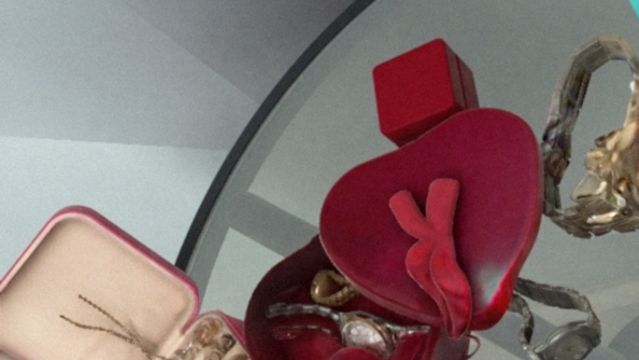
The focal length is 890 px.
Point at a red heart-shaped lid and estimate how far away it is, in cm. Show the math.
Location: (412, 249)
Opposite edges: (379, 304), (514, 113)
Span in the image = sqrt((514 - 379)**2 + (304 - 113)**2) = 234 px
True span ~ 13.0 cm
Distance from the camera = focal length * true span / span in the image = 890 * 13.0 / 234 = 49.4 cm
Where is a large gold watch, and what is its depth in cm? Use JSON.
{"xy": [622, 172], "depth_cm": 44.6}
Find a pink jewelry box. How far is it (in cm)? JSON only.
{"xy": [90, 299], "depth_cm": 57.4}
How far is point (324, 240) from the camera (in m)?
0.506
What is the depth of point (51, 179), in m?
0.866
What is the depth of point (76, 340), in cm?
57.8
